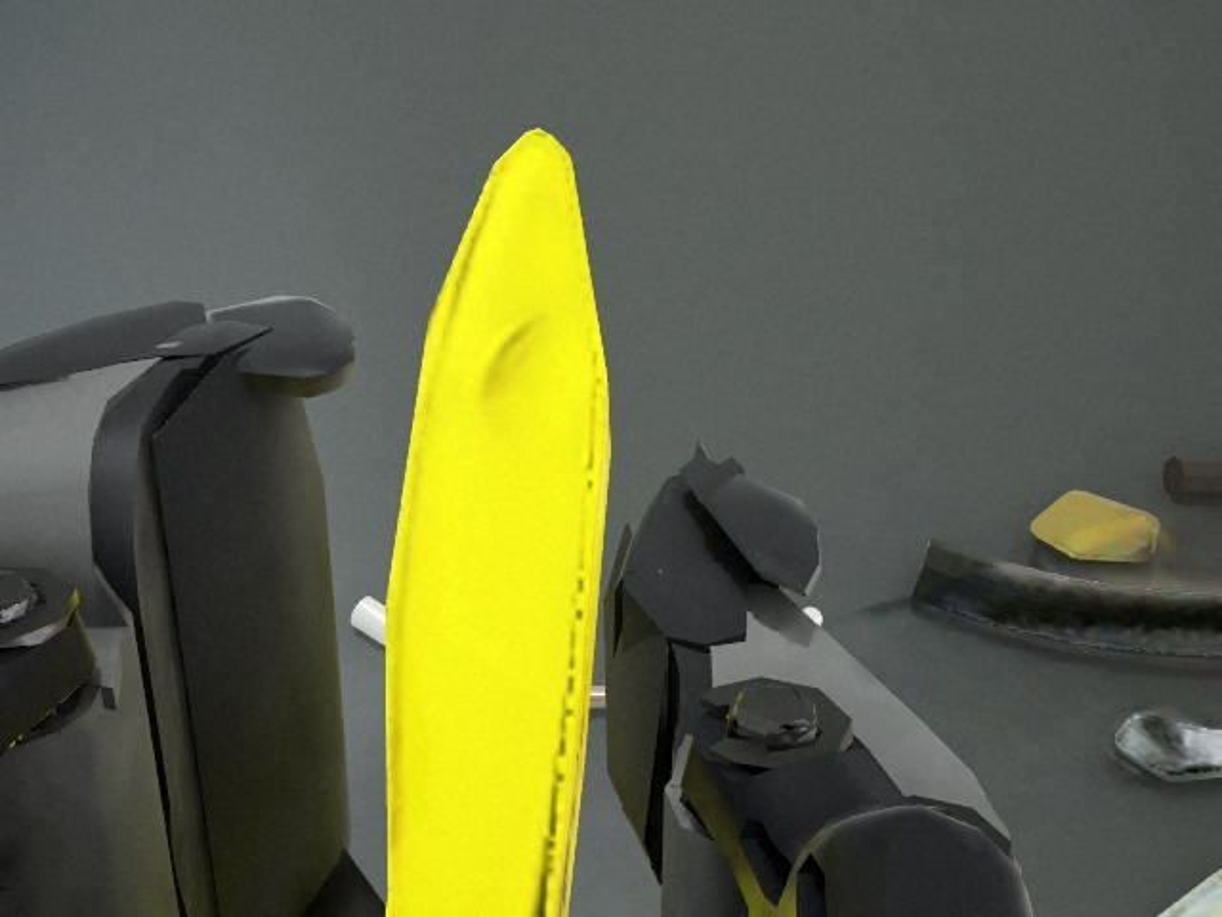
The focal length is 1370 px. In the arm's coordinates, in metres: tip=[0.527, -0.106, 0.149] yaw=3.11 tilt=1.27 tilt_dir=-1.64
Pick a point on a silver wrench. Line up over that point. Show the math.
Silver wrench: pixel (1200, 753)
Where the gripper would land: below the image
Gap right in the image ≈ 0.139 m
Gap up in the image ≈ 0.070 m
Image right, in the arm's axes = (cos(yaw), sin(yaw)) = (cos(3.11), sin(3.11)) = (-1.000, 0.032)
Image up, in the arm's axes = (-sin(yaw), cos(yaw)) = (-0.032, -1.000)
Move = gap right · image right + gap up · image up = 0.139 · (-1.000, 0.032) + 0.070 · (-0.032, -1.000) = (-0.141, -0.066) m
New position = tip + move = (0.527, -0.106) + (-0.141, -0.066) = (0.386, -0.172) m
Distance to move = √((-0.141)² + (-0.066)²) = 0.156 m
Already lined up (within 0.02 m)? 0.156 ≥ 0.02, so no
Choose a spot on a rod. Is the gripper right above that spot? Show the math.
Rod: pixel (1192, 472)
Where the gripper would land: below the image
Gap right in the image ≈ 0.163 m
Gap up in the image ≈ 0.151 m
Image right, in the arm's axes = (cos(yaw), sin(yaw)) = (cos(3.11), sin(3.11)) = (-1.000, 0.032)
Image up, in the arm's axes = (-sin(yaw), cos(yaw)) = (-0.032, -1.000)
Move = gap right · image right + gap up · image up = 0.163 · (-1.000, 0.032) + 0.151 · (-0.032, -1.000) = (-0.168, -0.146) m
New position = tip + move = (0.527, -0.106) + (-0.168, -0.146) = (0.359, -0.252) m
Distance to move = √((-0.168)² + (-0.146)²) = 0.223 m
Lined up (within 0.02 m)? 0.223 ≥ 0.02, so no
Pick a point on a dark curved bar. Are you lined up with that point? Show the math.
Dark curved bar: pixel (1095, 602)
Where the gripper would land: below the image
Gap right in the image ≈ 0.124 m
Gap up in the image ≈ 0.101 m
Image right, in the arm's axes = (cos(yaw), sin(yaw)) = (cos(3.11), sin(3.11)) = (-1.000, 0.032)
Image up, in the arm's axes = (-sin(yaw), cos(yaw)) = (-0.032, -1.000)
Move = gap right · image right + gap up · image up = 0.124 · (-1.000, 0.032) + 0.101 · (-0.032, -1.000) = (-0.127, -0.097) m
New position = tip + move = (0.527, -0.106) + (-0.127, -0.097) = (0.400, -0.203) m
Distance to move = √((-0.127)² + (-0.097)²) = 0.160 m
Lined up (within 0.02 m)? 0.160 ≥ 0.02, so no
